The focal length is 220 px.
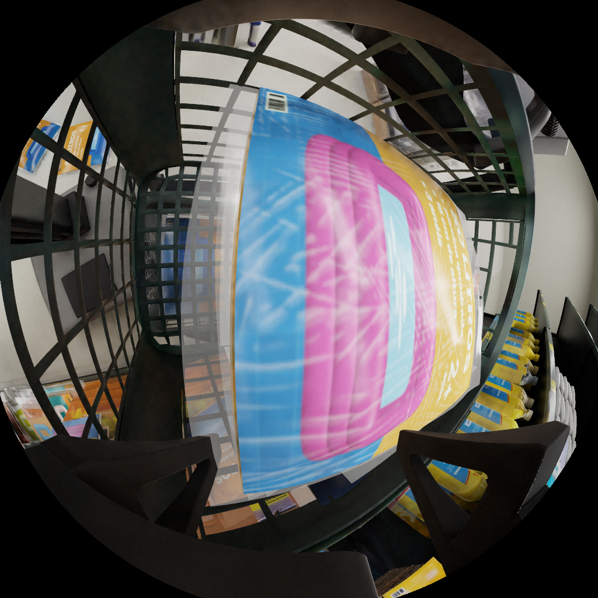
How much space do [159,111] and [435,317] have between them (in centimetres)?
25.0

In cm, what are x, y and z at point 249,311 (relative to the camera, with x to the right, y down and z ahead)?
(-1.8, 0.5, 7.8)

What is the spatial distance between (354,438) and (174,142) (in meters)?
0.28

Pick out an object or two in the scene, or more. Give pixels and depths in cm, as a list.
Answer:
- green shopping trolley (426, 104): 9.6 cm
- pool pack (380, 278): 9.8 cm

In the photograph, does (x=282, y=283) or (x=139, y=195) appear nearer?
(x=282, y=283)

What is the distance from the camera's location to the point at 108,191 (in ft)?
1.44

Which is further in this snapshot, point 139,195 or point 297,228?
point 139,195

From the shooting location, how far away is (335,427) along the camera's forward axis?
0.291 ft

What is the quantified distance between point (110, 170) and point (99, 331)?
2.109ft

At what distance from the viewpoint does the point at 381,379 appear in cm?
9.8

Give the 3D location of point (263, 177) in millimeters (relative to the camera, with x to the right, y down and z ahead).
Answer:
(-15, -52, 82)

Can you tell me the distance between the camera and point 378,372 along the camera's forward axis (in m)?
0.10

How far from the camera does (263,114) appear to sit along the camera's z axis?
0.286 ft

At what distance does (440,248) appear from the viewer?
13.6 cm

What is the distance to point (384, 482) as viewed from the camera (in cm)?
12.1

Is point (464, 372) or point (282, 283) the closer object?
point (282, 283)

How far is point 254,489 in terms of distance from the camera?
0.08m

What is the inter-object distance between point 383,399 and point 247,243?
0.328 feet
